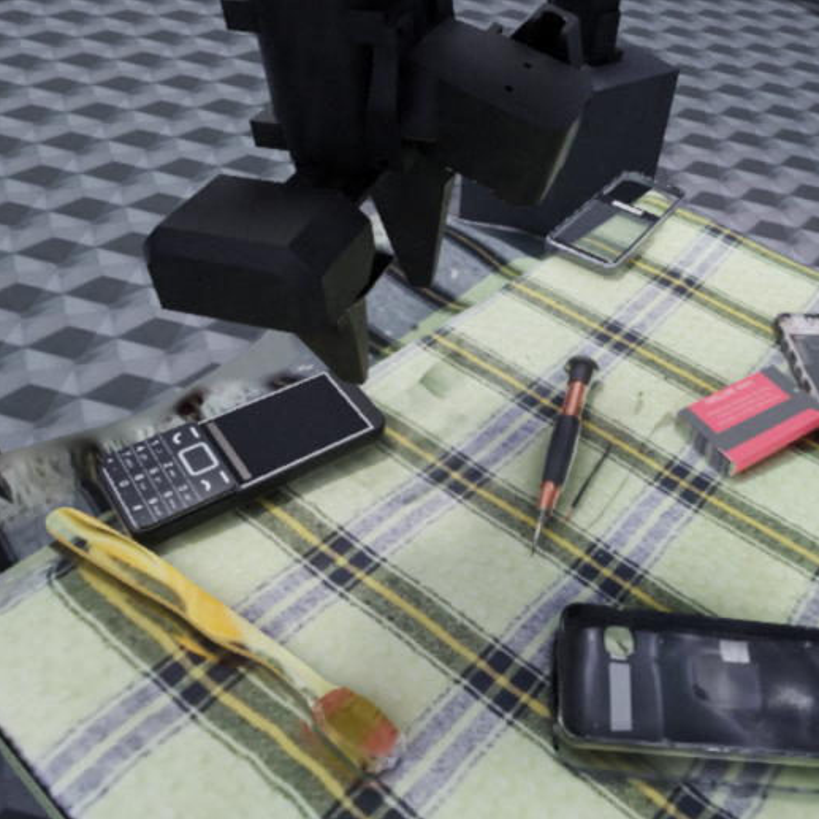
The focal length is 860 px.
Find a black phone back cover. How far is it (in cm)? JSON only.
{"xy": [610, 664], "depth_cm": 33.8}
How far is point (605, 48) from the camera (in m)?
0.77
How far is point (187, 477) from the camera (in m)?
0.37
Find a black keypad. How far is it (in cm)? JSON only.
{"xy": [192, 480], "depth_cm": 36.7}
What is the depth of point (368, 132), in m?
0.28
